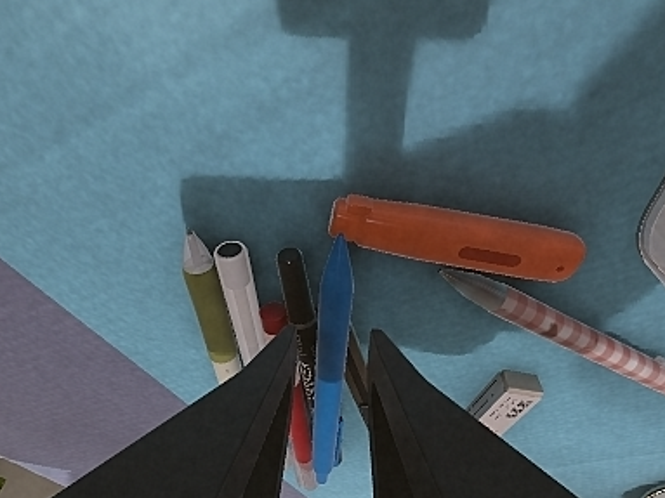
Please estimate the real-world length of the orange rounded case seen at 526,242, taking its longest visible dimension. Round it. 7 cm.
